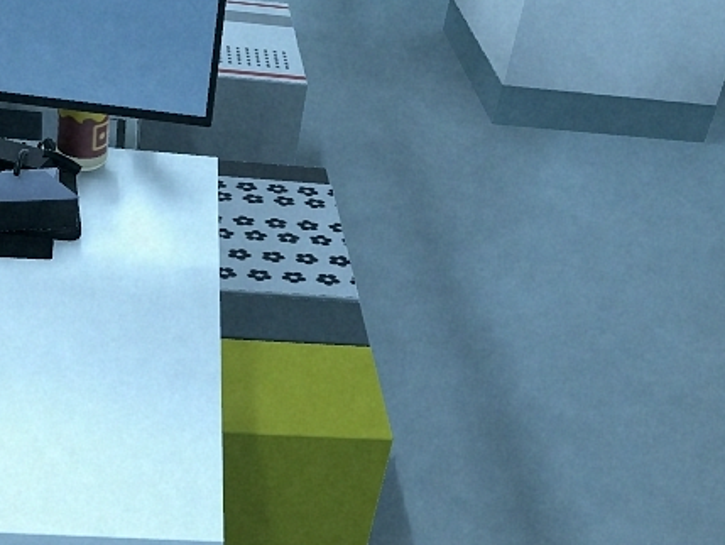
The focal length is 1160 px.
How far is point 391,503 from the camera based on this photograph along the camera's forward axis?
212.1 cm

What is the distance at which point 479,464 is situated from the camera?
225.2cm

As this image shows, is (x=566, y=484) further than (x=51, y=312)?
Yes

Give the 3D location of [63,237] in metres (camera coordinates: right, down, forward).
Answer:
(-0.332, -0.038, 1.273)

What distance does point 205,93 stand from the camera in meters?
1.233

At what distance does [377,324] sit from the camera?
2580 millimetres

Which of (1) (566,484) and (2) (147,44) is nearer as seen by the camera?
(2) (147,44)

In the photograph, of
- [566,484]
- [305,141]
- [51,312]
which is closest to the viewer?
[51,312]

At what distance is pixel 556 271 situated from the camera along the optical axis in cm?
290.2

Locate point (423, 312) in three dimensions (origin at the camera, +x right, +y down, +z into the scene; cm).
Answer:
(13.8, 9.0, 265.0)

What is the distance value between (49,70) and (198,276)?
0.895 feet

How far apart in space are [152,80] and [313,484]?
0.681 metres

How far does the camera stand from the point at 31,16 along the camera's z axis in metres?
1.173

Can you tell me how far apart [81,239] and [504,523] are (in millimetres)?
1130

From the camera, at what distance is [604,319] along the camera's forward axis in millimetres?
2759

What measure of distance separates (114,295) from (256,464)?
0.484 metres

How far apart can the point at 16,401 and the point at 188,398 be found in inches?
6.23

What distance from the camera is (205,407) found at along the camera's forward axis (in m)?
1.091

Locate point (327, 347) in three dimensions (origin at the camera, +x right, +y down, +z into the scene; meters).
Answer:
(-0.055, 0.114, 1.772)

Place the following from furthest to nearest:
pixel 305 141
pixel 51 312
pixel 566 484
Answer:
1. pixel 305 141
2. pixel 566 484
3. pixel 51 312

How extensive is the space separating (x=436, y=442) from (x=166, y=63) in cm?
125.6

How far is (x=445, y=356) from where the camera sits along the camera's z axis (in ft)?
8.282
